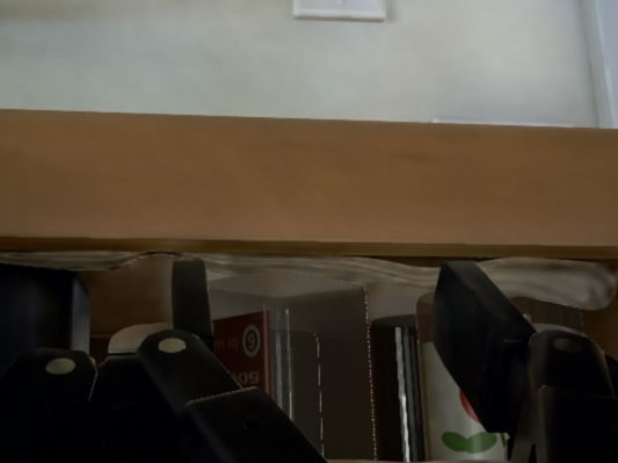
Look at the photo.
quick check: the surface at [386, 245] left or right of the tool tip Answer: right
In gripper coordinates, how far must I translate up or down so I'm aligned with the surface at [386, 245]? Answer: down by 1.1 cm
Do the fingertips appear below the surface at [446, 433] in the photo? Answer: no
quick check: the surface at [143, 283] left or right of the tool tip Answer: left
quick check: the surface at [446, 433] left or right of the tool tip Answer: right
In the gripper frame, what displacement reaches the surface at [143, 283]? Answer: left by 4.9 cm, then down by 5.0 cm, then forward by 11.2 cm
